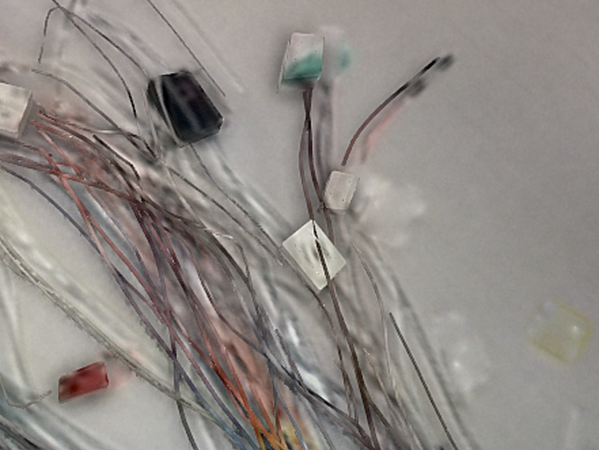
[request] what's the real distance the black connector at column 192, row 120 to the loose white connector at column 306, row 254
Use inches. A rough figure will do. Leave out the unit.
[reply] 3
[request] Estimate how far the point at column 63, row 89 lies from the point at column 146, row 290 in the physical scene. Use inches. A rough figure will do. Leave out the unit.
[reply] 4
[request] What distance separates the loose white connector at column 306, row 254 from the camera in inches? A rough figure will do. Leave out the unit.
[reply] 15
[request] Estimate the camera's range to the black connector at column 192, row 120. Use inches. A rough figure will do. Leave out the unit.
[reply] 15
[request] Please report the distance between the lens and the point at column 302, row 99. Use inches. A rough figure will do. Leave out the unit.
[reply] 16
[request] From where this photo was taken, how far away is the point at column 450, row 165 in inches? A rough figure will do. Leave out the unit.
[reply] 17
[request] Is the point at column 146, row 290 out past 30 inches from the camera? True or false?
[reply] False.
